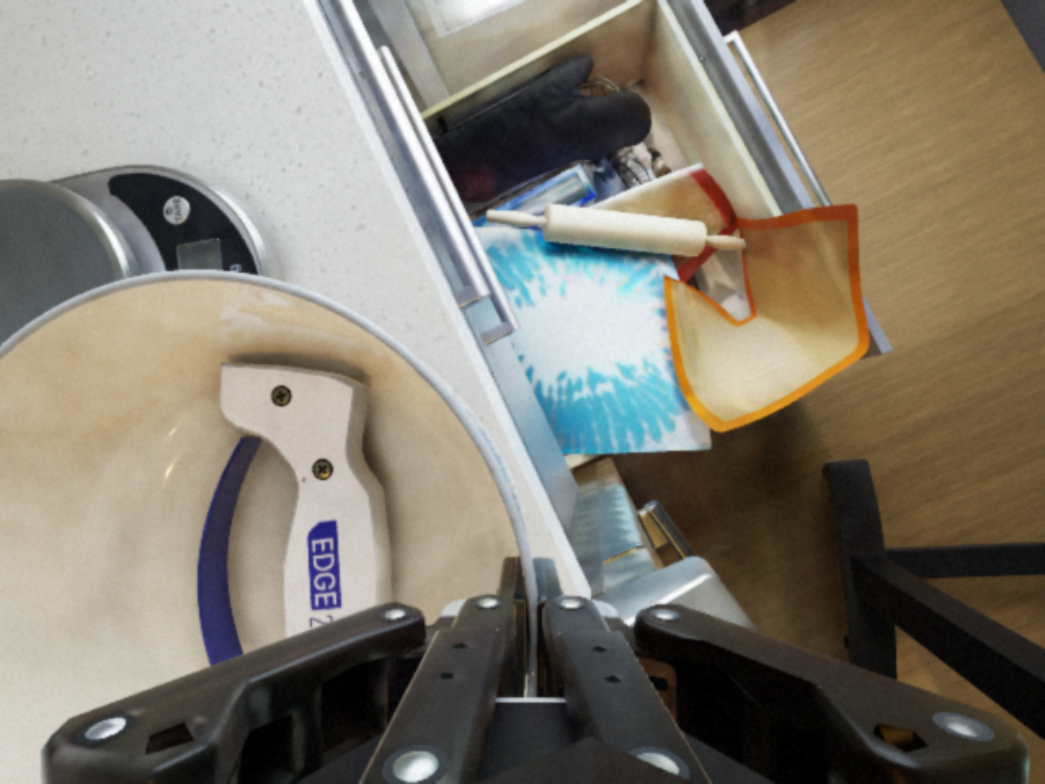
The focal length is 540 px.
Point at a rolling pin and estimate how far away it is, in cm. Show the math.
Position in the image: (585, 222)
Endpoints: (486, 215), (746, 244)
Size in the image = √((746 − 486)² + (244 − 215)²) = 262 px
Real size ≈ 44.7 cm
Depth = focal length × real size / size in the image = 540 × 44.7 / 262 = 92.1 cm
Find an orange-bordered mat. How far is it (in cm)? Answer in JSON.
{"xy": [823, 278], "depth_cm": 76.6}
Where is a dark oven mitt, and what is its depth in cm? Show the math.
Position in the image: (559, 118)
Endpoints: (527, 88), (557, 167)
Size in the image = √((557 − 527)² + (167 − 88)²) = 85 px
Real size ≈ 13.8 cm
Depth = focal length × real size / size in the image = 540 × 13.8 / 85 = 87.7 cm
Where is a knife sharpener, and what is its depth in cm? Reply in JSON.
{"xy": [345, 494], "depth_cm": 18.3}
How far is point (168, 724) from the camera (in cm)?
7.2
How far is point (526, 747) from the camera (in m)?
0.072
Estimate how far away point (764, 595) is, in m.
1.105
